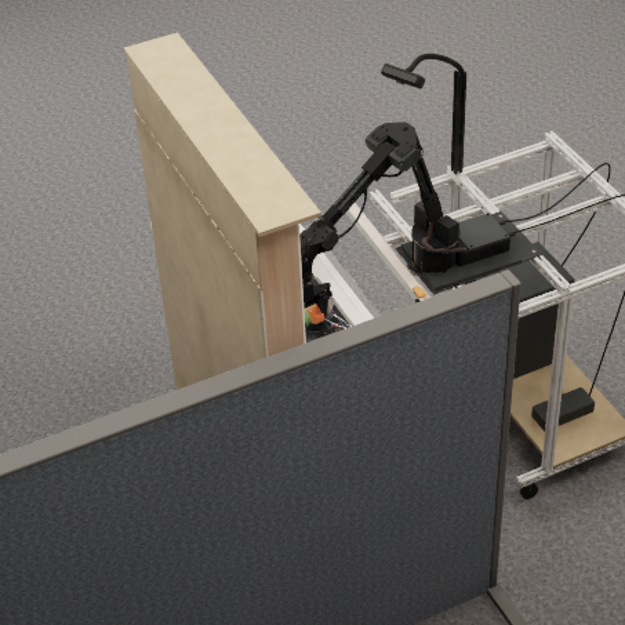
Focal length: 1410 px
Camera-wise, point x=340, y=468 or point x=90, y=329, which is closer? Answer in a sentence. Of point x=340, y=468 and point x=90, y=329, the lower depth value goes to point x=340, y=468.
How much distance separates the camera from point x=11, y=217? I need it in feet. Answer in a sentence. Point x=11, y=217 has a depth from the camera of 13.4 feet.
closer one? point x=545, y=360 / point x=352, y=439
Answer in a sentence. Checking point x=545, y=360 against point x=352, y=439, the one with less depth is point x=352, y=439.
